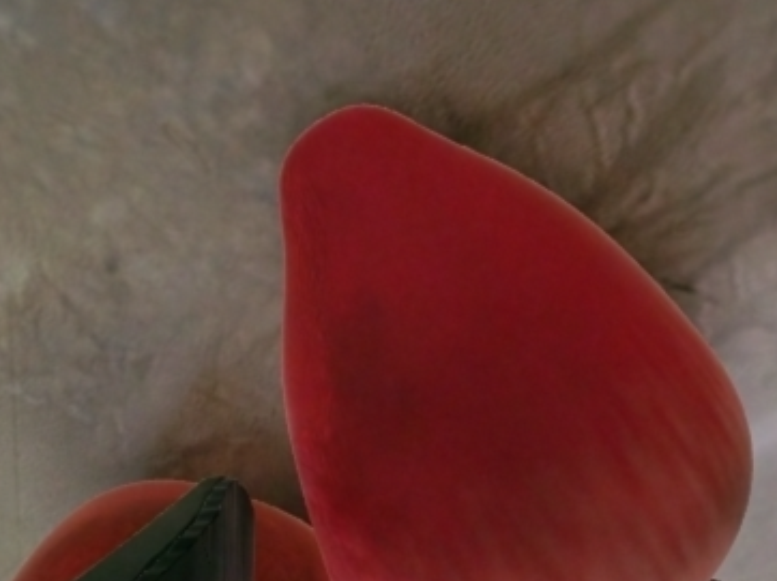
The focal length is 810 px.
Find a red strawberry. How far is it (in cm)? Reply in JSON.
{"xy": [516, 534], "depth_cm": 8.9}
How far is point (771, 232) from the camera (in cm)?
12.1
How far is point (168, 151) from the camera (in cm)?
12.4
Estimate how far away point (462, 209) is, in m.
0.09
